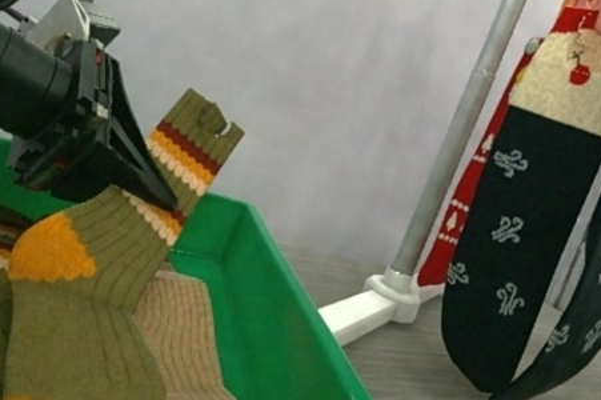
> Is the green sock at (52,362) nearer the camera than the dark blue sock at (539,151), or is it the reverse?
The green sock
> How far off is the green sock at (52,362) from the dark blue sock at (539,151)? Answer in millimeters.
329 mm
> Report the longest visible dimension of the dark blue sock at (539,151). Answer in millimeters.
273 mm
